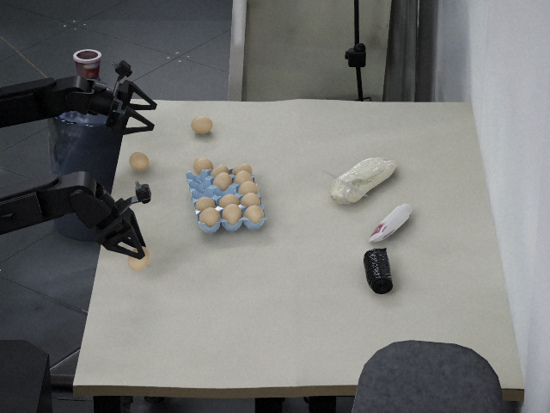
> I need the actual distance from the brown egg near (135, 264) to the black roll near (375, 268), not the on-screen one. (Unit: meters)
About 0.47 meters.
> depth from camera for the brown egg near (135, 264)
(Unit: meters)
About 3.85 meters.
> distance from camera to the black roll near (375, 268)? (Unit: meters)
About 3.87 meters.
> Camera distance of the point at (256, 215)? (Unit: meters)
About 4.05 meters.
> camera distance: the point at (326, 63) less than the point at (341, 224)?
No.
> Tell me the distance from the viewpoint to the point at (424, 185). (Unit: meters)
About 4.26 meters.
> Along the viewing direction, how far away is the point at (131, 280)? (Unit: meters)
About 3.90 meters.
> How far is the point at (406, 228) from me, looking through this camera? (Unit: meters)
About 4.09 meters.
